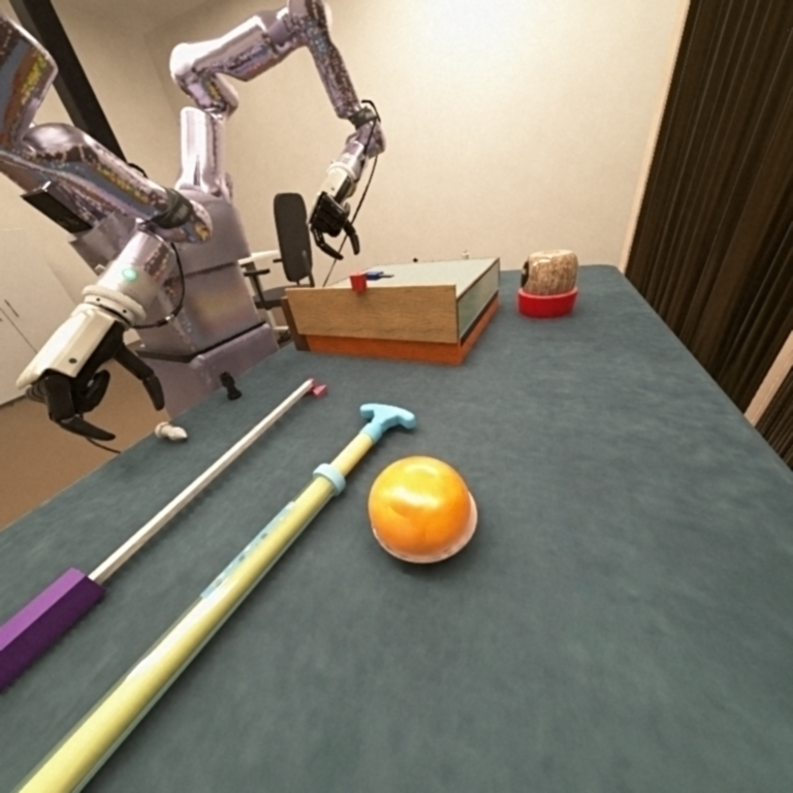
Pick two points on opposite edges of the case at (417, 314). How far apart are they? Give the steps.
True span ≈ 41.2 cm
Edges: (288, 323), (494, 310)
Apparent span = sqrt((494 - 288)^2 + (323 - 310)^2) = 206 px
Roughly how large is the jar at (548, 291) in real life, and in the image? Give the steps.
True span ≈ 13.8 cm
Edges: (548, 249), (548, 319)
Apparent span = 319 - 249 = 70 px
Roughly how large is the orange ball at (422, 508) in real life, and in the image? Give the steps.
True span ≈ 6.9 cm
Edges: (384, 470), (455, 542)
Apparent span = sqrt((455 - 384)^2 + (542 - 470)^2) = 101 px
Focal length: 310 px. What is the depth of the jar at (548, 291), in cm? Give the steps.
Depth = focal length * true span / apparent span = 310 * 13.8 / 70 = 61.1 cm
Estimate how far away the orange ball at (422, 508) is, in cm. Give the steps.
Depth = focal length * true span / apparent span = 310 * 6.9 / 101 = 21.2 cm
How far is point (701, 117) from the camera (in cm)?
90.9
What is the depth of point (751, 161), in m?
0.856
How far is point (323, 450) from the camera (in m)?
0.360
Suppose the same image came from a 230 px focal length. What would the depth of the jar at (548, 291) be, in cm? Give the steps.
Depth = focal length * true span / apparent span = 230 * 13.8 / 70 = 45.3 cm
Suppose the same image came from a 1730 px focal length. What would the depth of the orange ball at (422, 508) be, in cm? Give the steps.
Depth = focal length * true span / apparent span = 1730 * 6.9 / 101 = 118.2 cm
